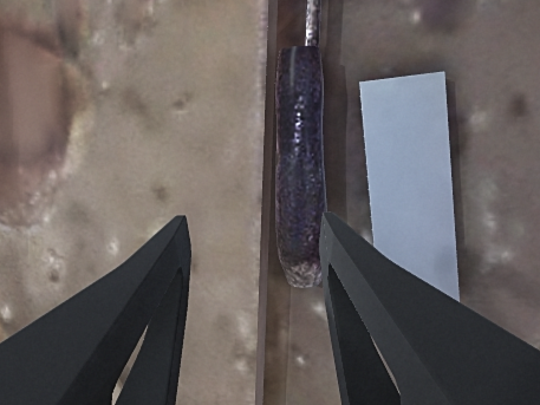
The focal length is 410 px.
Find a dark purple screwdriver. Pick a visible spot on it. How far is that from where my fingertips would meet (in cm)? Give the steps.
Where the fingertips would meet: at (254, 230), depth ~ 11.8 cm
Dark purple screwdriver: at (307, 209), depth ~ 18.3 cm
Forward = object depth - fingertip depth = 18.3 - 11.8 = 6.5 cm
Right of the fingertips ~ 2.5 cm
Down from the fingertips ~ -0.5 cm
Distance = sqrt(forward**2 + right**2 + down**2) = sqrt(6.5**2 + 2.5**2 + (-0.5)**2) = 7.0 cm
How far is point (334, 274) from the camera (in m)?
0.106
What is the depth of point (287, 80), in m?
0.175
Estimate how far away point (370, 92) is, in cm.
18.0
